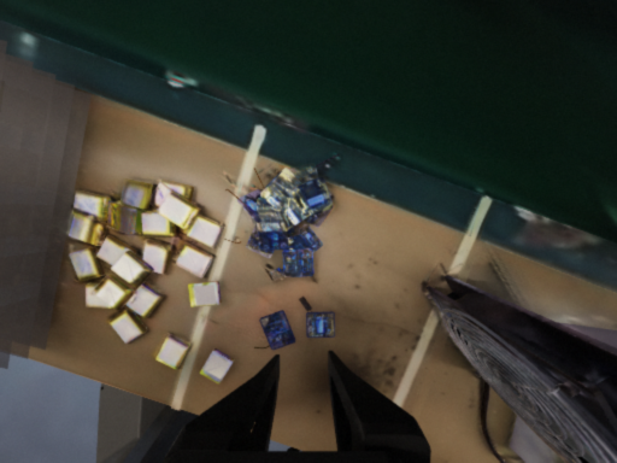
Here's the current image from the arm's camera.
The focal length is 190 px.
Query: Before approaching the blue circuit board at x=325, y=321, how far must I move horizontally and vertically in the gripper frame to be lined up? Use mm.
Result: 23 mm right / 14 mm down.
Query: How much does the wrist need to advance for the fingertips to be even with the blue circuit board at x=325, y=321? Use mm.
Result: 74 mm.
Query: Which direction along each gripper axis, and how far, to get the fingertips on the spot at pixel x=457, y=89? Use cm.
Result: 15.8 cm right / 23.4 cm up / 7.9 cm forward.
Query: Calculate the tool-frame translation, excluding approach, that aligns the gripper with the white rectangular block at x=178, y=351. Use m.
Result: 0.141 m left / 0.047 m down.
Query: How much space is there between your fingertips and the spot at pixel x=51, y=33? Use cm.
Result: 39.5 cm.
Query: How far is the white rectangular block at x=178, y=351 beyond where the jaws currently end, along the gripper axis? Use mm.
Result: 72 mm.
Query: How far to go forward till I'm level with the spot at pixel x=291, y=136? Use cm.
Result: 7.8 cm.
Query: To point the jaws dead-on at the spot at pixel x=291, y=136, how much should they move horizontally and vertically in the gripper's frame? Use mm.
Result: 15 mm left / 186 mm up.
